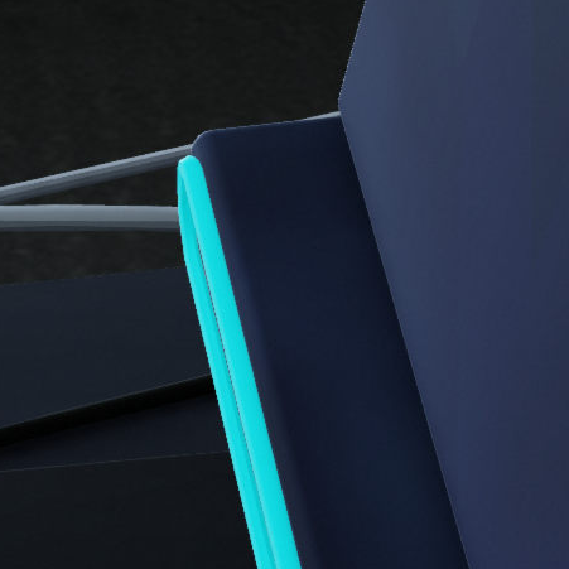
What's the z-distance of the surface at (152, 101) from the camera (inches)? 99.2
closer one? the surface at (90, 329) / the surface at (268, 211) surface at (268, 211)
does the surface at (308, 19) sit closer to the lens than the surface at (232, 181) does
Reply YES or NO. NO
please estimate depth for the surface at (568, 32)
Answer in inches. 35.4
